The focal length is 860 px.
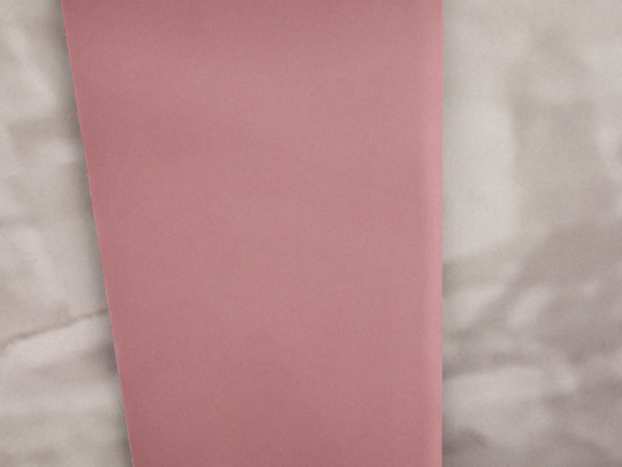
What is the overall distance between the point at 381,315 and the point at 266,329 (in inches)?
0.93

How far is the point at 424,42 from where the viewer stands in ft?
0.515

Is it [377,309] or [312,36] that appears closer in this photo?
[312,36]

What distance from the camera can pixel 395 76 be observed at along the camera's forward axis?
15.9 cm

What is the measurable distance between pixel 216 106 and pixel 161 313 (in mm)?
44

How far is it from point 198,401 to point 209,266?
0.102ft

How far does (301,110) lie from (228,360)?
0.055 metres

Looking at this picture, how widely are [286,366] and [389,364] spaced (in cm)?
2.2

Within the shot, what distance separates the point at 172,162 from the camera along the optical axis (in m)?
0.163

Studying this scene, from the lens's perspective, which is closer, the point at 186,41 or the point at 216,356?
the point at 186,41

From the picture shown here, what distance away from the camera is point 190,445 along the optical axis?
18.6cm

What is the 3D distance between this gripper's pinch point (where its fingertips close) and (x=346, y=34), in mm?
57

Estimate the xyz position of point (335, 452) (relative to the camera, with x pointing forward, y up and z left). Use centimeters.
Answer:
(18.9, -4.8, -0.5)

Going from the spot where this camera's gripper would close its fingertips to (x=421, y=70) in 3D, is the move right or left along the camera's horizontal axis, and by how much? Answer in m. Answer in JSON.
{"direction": "right", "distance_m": 0.022}

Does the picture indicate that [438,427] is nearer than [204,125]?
No

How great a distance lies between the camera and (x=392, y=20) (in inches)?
6.11

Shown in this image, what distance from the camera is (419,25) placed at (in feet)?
0.511

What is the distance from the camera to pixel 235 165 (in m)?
0.164

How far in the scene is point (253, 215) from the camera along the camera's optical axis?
16.8cm

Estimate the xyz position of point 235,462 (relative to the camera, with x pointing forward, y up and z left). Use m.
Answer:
(0.189, -0.050, 0.017)

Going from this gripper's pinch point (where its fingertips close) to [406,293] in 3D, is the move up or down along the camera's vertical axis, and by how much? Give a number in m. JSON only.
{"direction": "down", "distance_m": 0.019}

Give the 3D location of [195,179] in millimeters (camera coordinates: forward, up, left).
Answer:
(165, 10, 22)

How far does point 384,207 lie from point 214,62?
0.043 metres

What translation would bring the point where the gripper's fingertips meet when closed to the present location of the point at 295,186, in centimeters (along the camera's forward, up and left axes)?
(5.9, 0.2, 0.1)

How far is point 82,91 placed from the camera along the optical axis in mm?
157
